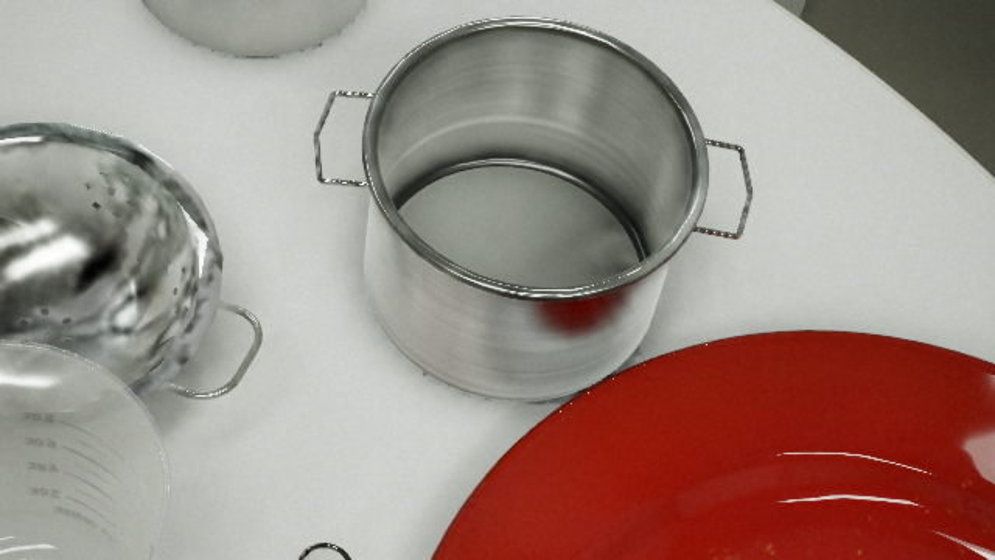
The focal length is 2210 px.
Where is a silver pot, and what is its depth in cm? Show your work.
Pixel: (576, 131)
Edge pixels: (381, 327), (643, 55)
Size in pixels = sqrt((643 - 381)**2 + (327 - 55)**2) = 378 px
Physical size ~ 11.0 cm
Depth = focal length * physical size / size in pixels = 2210 * 11.0 / 378 = 64.3 cm
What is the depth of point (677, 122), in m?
0.635
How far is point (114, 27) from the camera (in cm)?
71.0
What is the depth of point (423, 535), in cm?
62.4
